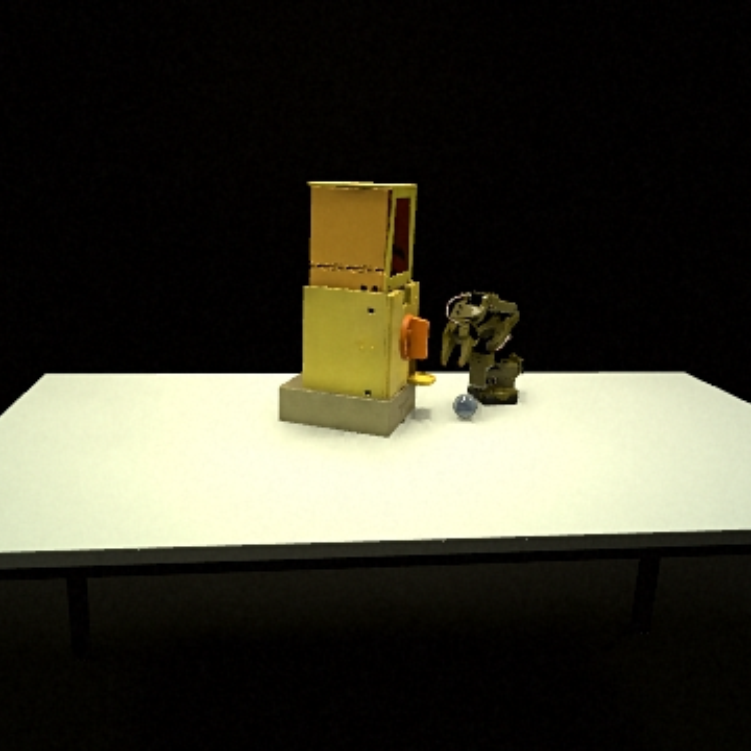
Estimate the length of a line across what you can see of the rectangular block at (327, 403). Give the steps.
True size ≈ 27.2 cm
Edge pixels: (279, 399), (410, 412)
Size in pixels = √((410 - 279)² + (412 - 399)²) = 132 px
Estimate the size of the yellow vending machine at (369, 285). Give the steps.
True size ≈ 39.5 cm
Edge pixels: (369, 184), (369, 396)
Size in pixels = 396 - 184 = 212 px
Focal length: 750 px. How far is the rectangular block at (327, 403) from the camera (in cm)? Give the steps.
Distance = focal length · true size / size in pixels = 750 · 27.2 / 132 = 154.5 cm
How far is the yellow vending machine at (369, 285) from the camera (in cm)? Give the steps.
Distance = focal length · true size / size in pixels = 750 · 39.5 / 212 = 139.7 cm
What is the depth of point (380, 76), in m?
2.578
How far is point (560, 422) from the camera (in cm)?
155.1
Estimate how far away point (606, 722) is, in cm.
176.6
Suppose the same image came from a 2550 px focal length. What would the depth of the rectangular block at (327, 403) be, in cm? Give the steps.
Distance = focal length · true size / size in pixels = 2550 · 27.2 / 132 = 525.5 cm
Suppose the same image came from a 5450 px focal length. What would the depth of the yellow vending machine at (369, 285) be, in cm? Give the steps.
Distance = focal length · true size / size in pixels = 5450 · 39.5 / 212 = 1015.4 cm
